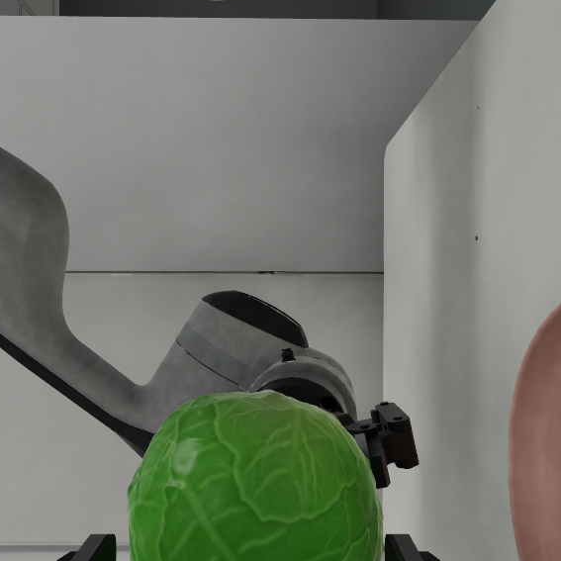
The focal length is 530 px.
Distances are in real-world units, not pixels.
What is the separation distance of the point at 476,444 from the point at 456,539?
4.32 inches

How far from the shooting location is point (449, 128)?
514 mm

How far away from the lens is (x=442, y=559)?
1.710 feet

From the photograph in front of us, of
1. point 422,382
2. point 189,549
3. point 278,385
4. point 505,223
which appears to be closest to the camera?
point 189,549

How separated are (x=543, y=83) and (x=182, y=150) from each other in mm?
595

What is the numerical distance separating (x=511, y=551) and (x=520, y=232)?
223 millimetres

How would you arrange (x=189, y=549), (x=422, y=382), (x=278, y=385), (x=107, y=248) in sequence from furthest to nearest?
(x=107, y=248) → (x=422, y=382) → (x=278, y=385) → (x=189, y=549)

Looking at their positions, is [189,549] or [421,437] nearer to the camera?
[189,549]

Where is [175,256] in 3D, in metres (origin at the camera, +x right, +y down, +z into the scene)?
(-0.160, -0.036, 0.813)

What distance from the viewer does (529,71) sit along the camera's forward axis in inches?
13.91

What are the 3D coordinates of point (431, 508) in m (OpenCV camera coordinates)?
(0.159, 0.239, 0.558)

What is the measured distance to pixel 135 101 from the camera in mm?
840

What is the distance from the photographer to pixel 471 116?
45.7cm

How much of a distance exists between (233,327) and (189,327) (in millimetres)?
45

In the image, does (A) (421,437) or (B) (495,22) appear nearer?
(B) (495,22)

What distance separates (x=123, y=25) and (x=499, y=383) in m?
0.785

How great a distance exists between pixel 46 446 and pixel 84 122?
0.505m

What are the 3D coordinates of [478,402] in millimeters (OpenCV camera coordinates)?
(162, 99, 435)

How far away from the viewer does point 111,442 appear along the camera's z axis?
80.8cm

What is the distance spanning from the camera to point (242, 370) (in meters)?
0.464

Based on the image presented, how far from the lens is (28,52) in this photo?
2.778 feet

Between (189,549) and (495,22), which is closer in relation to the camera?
(189,549)

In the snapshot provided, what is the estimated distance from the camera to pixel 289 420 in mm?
195
